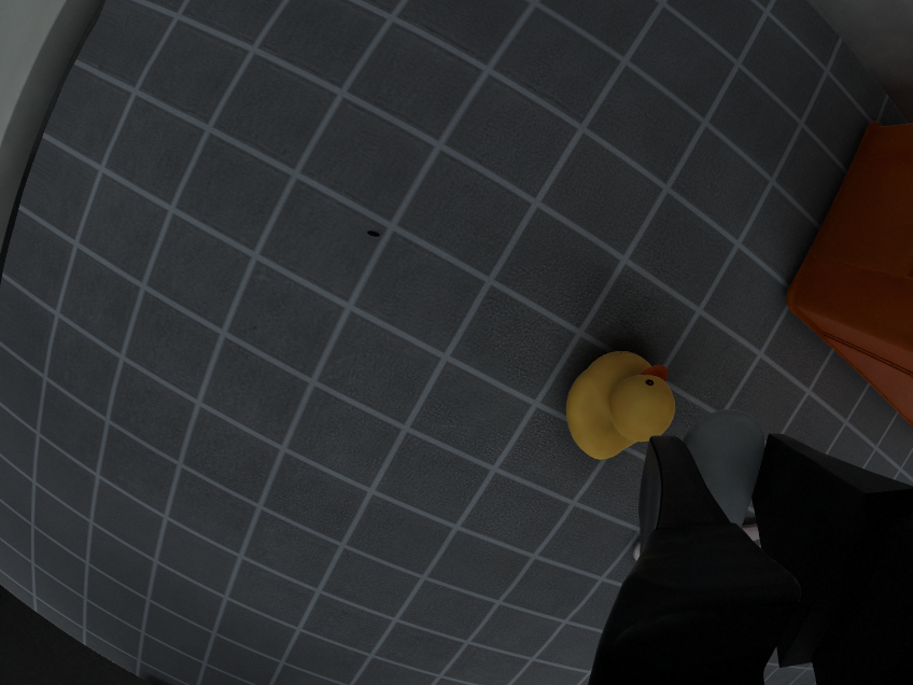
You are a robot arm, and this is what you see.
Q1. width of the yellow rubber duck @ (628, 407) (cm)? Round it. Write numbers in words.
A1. Five centimetres

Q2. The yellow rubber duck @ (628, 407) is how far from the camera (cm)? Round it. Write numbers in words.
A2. Twenty centimetres

